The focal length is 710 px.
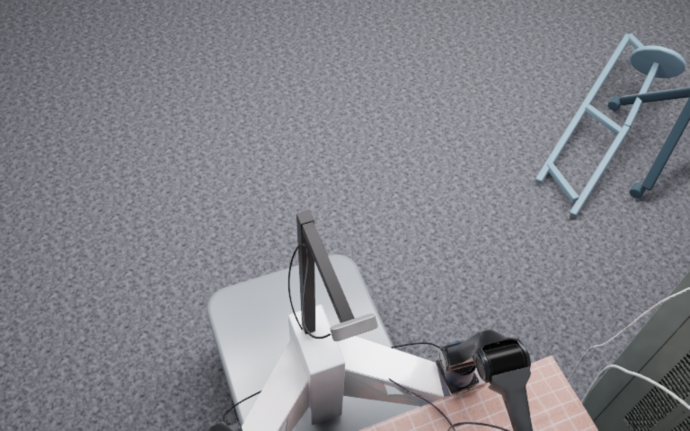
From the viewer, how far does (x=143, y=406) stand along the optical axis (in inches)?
99.44

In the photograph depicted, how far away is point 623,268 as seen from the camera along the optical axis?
9.567 ft

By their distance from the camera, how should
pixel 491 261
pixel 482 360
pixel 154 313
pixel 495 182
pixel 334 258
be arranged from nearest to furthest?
1. pixel 482 360
2. pixel 334 258
3. pixel 154 313
4. pixel 491 261
5. pixel 495 182

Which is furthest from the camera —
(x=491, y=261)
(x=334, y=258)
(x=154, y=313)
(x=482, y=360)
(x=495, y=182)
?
(x=495, y=182)

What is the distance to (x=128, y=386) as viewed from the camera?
2.567 meters

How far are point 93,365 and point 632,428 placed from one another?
1851mm

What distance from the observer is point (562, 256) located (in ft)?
9.657

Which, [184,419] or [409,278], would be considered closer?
[184,419]

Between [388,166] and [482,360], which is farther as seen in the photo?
[388,166]

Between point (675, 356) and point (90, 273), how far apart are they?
83.84 inches

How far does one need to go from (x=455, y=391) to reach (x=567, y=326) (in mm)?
1131

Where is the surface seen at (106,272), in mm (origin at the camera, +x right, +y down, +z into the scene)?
(-956, 229, 2839)

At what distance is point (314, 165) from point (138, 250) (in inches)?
33.37

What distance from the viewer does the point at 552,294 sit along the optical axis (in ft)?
9.311

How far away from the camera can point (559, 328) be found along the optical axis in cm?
275.1

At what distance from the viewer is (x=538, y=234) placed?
9.853 feet

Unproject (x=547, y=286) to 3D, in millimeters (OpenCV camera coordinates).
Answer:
(817, 288, 2857)

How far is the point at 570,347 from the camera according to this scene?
270.6cm

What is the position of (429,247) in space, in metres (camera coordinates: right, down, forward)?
(0.354, 0.133, 2.951)

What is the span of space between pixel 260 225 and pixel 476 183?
3.203 feet

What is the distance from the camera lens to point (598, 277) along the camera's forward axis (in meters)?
2.890

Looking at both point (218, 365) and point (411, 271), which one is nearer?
point (218, 365)

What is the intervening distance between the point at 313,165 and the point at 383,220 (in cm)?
42.6
